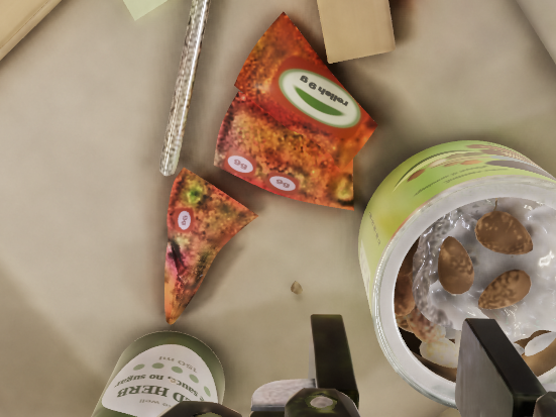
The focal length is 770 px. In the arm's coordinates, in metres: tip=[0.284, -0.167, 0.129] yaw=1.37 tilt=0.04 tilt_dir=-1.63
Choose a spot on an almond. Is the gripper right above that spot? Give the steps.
Almond: pixel (451, 266)
Spot straight below the gripper: (352, 192)
Gap right in the picture ≈ 0.033 m
Gap up in the picture ≈ -0.014 m
Picture right, in the arm's axes = (cos(yaw), sin(yaw)) = (cos(1.37), sin(1.37)) = (0.199, 0.980)
Picture up, in the arm's axes = (-sin(yaw), cos(yaw)) = (-0.980, 0.199)
Move = gap right × picture right + gap up × picture up = 0.033 × (0.199, 0.980) + (-0.014) × (-0.980, 0.199) = (0.020, 0.030) m
Goal = tip + move = (0.284, -0.167) + (0.020, 0.030) = (0.304, -0.137) m
Length of the move = √(0.020² + 0.030²) = 0.036 m
Lined up (within 0.02 m)? 0.036 ≥ 0.02, so no
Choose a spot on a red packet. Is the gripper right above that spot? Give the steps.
Red packet: pixel (308, 169)
Spot straight below the gripper: (352, 192)
Gap right in the picture ≈ -0.019 m
Gap up in the picture ≈ 0.012 m
Picture right, in the arm's axes = (cos(yaw), sin(yaw)) = (cos(1.37), sin(1.37)) = (0.199, 0.980)
Picture up, in the arm's axes = (-sin(yaw), cos(yaw)) = (-0.980, 0.199)
Move = gap right × picture right + gap up × picture up = -0.019 × (0.199, 0.980) + 0.012 × (-0.980, 0.199) = (-0.016, -0.016) m
Goal = tip + move = (0.284, -0.167) + (-0.016, -0.016) = (0.268, -0.183) m
Length of the move = √((-0.016)² + (-0.016)²) = 0.023 m
Lined up (within 0.02 m)? 0.023 ≥ 0.02, so no
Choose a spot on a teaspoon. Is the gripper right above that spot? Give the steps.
Teaspoon: pixel (194, 42)
Spot straight below the gripper: (352, 192)
Gap right in the picture ≈ -0.063 m
Gap up in the picture ≈ 0.058 m
Picture right, in the arm's axes = (cos(yaw), sin(yaw)) = (cos(1.37), sin(1.37)) = (0.199, 0.980)
Picture up, in the arm's axes = (-sin(yaw), cos(yaw)) = (-0.980, 0.199)
Move = gap right × picture right + gap up × picture up = -0.063 × (0.199, 0.980) + 0.058 × (-0.980, 0.199) = (-0.069, -0.050) m
Goal = tip + move = (0.284, -0.167) + (-0.069, -0.050) = (0.215, -0.217) m
Length of the move = √((-0.069)² + (-0.050)²) = 0.085 m
Lined up (within 0.02 m)? 0.085 ≥ 0.02, so no
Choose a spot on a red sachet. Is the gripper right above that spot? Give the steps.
Red sachet: pixel (292, 62)
Spot straight below the gripper: (352, 192)
Gap right in the picture ≈ -0.027 m
Gap up in the picture ≈ 0.052 m
Picture right, in the arm's axes = (cos(yaw), sin(yaw)) = (cos(1.37), sin(1.37)) = (0.199, 0.980)
Picture up, in the arm's axes = (-sin(yaw), cos(yaw)) = (-0.980, 0.199)
Move = gap right × picture right + gap up × picture up = -0.027 × (0.199, 0.980) + 0.052 × (-0.980, 0.199) = (-0.056, -0.016) m
Goal = tip + move = (0.284, -0.167) + (-0.056, -0.016) = (0.228, -0.183) m
Length of the move = √((-0.056)² + (-0.016)²) = 0.058 m
Lined up (within 0.02 m)? 0.058 ≥ 0.02, so no
